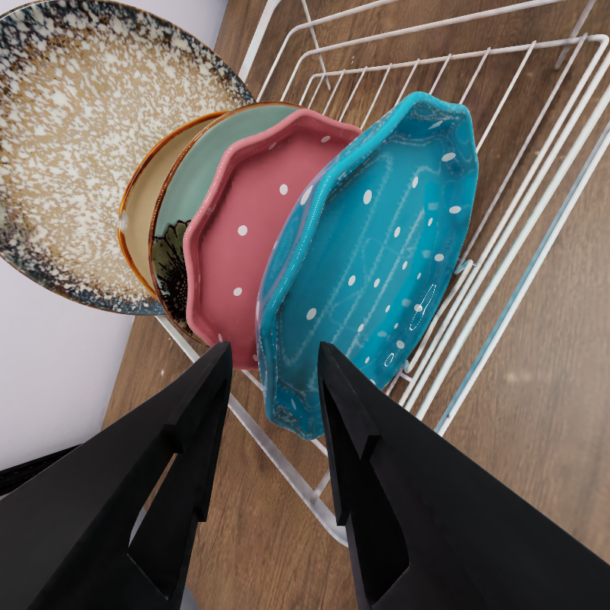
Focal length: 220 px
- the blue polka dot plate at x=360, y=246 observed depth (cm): 12
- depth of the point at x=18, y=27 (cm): 9
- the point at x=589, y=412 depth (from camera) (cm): 20
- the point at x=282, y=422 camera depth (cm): 11
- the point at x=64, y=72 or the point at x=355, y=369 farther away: point at x=64, y=72
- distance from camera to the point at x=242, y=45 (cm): 39
